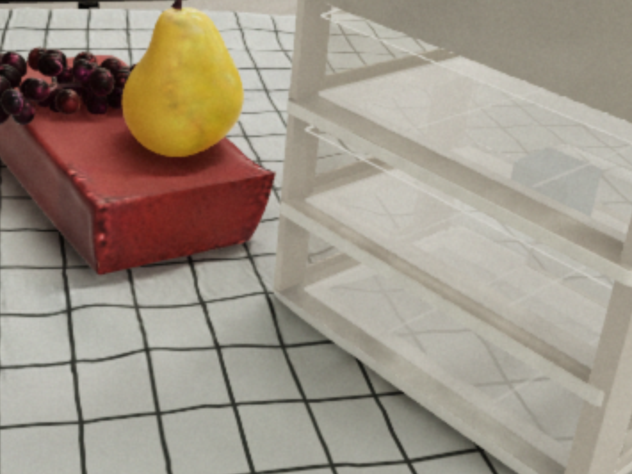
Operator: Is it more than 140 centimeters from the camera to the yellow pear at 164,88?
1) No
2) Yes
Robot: 1)
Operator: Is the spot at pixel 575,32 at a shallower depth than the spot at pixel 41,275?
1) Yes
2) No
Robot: 1)
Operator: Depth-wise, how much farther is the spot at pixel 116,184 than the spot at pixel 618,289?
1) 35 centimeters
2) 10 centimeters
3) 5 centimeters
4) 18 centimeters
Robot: 4)
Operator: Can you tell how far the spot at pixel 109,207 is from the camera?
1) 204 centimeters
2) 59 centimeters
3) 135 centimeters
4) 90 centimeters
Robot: 2)
